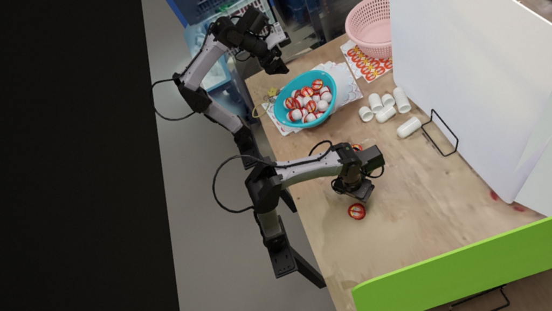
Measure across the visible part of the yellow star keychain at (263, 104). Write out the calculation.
Real span ≈ 17.2 cm
Endpoints: (254, 117), (277, 88)
Span in the image = √((277 − 254)² + (117 − 88)²) = 37 px
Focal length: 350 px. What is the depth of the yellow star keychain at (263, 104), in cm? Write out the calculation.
Distance from the camera = focal length × real span ÷ span in the image = 350 × 17.2 ÷ 37 = 162.7 cm
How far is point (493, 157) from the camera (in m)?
1.001
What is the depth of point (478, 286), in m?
0.873
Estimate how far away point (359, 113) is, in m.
1.368
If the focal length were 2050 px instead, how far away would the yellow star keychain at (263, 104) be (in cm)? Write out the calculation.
Distance from the camera = focal length × real span ÷ span in the image = 2050 × 17.2 ÷ 37 = 953.0 cm
